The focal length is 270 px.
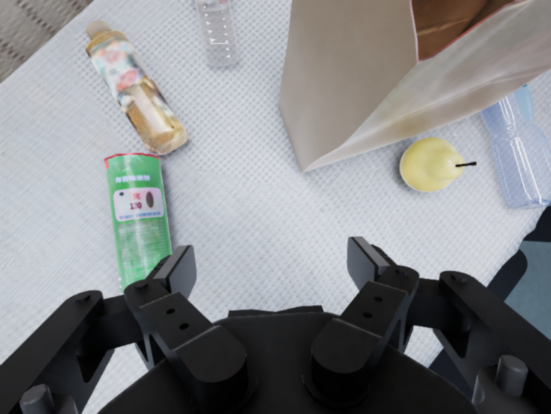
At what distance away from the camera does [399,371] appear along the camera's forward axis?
0.205 ft

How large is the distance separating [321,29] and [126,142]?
0.986 feet

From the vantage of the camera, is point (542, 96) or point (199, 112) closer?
point (199, 112)

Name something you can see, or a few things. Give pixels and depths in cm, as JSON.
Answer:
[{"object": "amber tea bottle", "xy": [113, 60], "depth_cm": 32.6}, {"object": "clear bottle", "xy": [217, 25], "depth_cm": 34.7}, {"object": "yellow pear", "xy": [438, 165], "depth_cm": 33.6}]

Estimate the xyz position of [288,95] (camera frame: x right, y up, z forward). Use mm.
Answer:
(17, 138, 332)

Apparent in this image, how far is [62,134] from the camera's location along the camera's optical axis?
367 millimetres

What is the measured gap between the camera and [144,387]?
61 mm

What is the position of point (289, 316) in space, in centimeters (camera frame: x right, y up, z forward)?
(0.4, -3.4, 8.3)

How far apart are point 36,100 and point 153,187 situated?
0.22 meters

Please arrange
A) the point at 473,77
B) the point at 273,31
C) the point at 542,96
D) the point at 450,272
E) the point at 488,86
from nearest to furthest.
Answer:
the point at 450,272 < the point at 473,77 < the point at 488,86 < the point at 273,31 < the point at 542,96

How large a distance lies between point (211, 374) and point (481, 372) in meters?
0.07

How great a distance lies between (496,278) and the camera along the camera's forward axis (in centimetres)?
102.8

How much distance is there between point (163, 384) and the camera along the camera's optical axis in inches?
2.43

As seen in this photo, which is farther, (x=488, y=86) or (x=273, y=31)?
(x=273, y=31)

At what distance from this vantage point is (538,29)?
7.46 inches

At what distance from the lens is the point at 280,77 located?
1.322 ft

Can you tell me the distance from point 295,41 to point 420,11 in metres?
0.16

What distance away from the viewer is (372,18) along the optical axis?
15.2 centimetres
